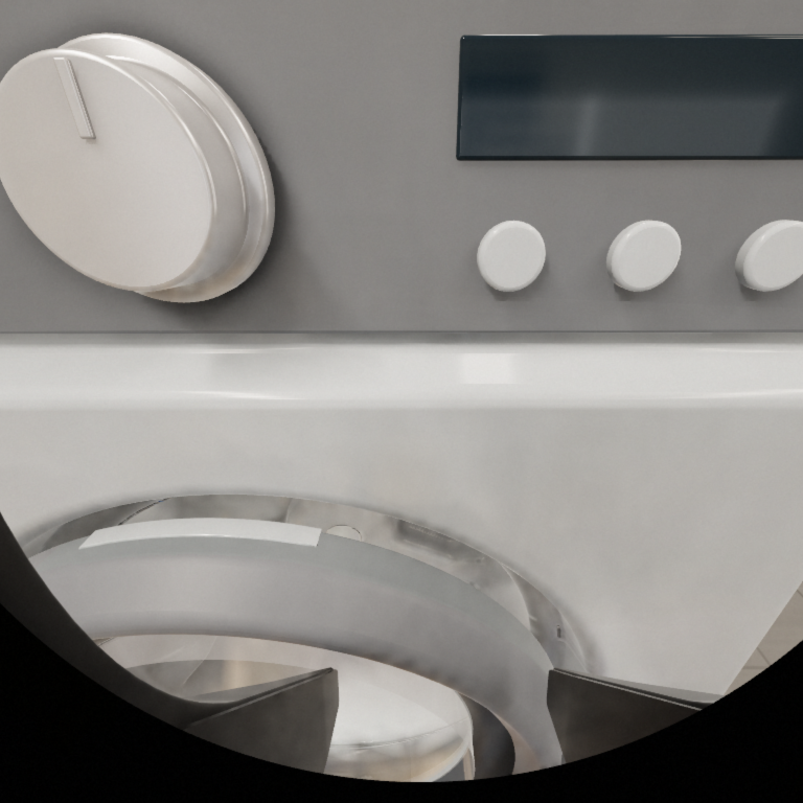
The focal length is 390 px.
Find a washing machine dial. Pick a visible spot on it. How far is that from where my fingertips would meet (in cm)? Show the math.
Where the fingertips would meet: at (442, 683), depth ≈ 10.7 cm
Washing machine dial: at (170, 194), depth ≈ 7.1 cm
Forward = object depth - fingertip depth = 7.1 - 10.7 = -3.6 cm
Right of the fingertips ≈ -5.2 cm
Down from the fingertips ≈ -11.6 cm
Distance = √(forward² + right² + down²) = √((-3.6)² + (-5.2)² + (-11.6)²) = 13.2 cm
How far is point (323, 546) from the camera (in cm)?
11.2
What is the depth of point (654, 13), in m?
0.074
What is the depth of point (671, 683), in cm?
15.6
